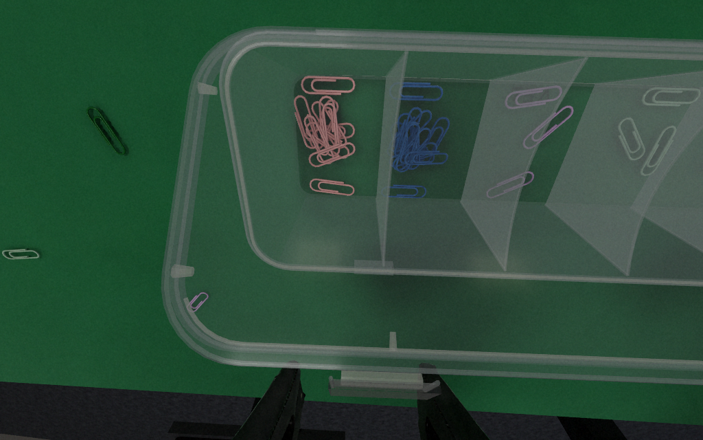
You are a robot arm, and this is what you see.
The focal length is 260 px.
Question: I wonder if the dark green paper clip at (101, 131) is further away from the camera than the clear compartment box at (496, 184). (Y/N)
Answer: Y

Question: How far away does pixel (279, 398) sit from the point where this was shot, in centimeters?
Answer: 7.1 cm from the camera.

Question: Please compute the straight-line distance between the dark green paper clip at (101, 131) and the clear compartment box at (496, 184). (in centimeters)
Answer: 20.7 cm

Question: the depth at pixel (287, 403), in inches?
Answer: Pixel (287, 403) sits about 2.8 in away.

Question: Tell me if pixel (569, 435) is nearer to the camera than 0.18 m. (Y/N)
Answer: N

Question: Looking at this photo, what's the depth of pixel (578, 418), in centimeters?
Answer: About 37.5 cm.

